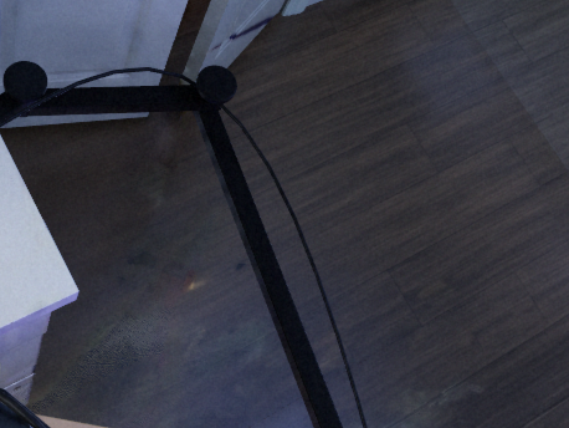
Q: For this photo, is the spot at pixel [149, 15] or the spot at pixel [436, 270] closer to the camera? Reply in plain English.
A: I'd say the spot at pixel [149, 15].
Q: depth from camera for the spot at pixel [215, 380]
Reply in plain English.
A: It's about 7.0 ft away.
Q: Which is further off, the spot at pixel [334, 51] or the spot at pixel [334, 388]? Reply in plain English.
A: The spot at pixel [334, 51] sits farther back.
Q: Quick check: how far is the spot at pixel [149, 15] from the spot at pixel [436, 270]? Reply in plain English.
A: Best guess: 3.2 ft.
Q: What's the z-distance of the spot at pixel [410, 46] from the camera? Reply in plain English.
A: 8.6 ft, roughly.
